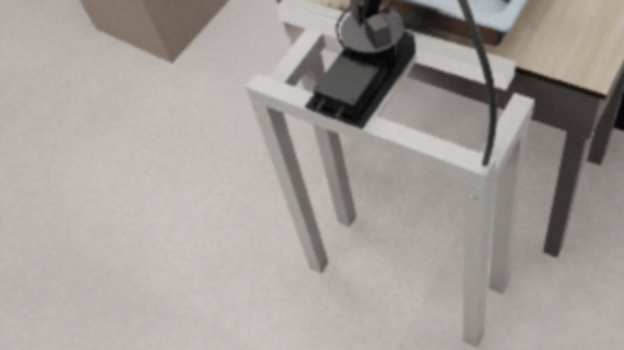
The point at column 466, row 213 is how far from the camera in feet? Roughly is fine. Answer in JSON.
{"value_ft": 4}
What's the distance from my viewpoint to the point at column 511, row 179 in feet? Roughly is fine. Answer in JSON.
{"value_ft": 5}
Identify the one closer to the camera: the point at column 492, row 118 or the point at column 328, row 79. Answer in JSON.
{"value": "point at column 492, row 118"}
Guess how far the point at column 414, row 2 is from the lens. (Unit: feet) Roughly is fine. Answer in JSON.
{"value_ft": 5}
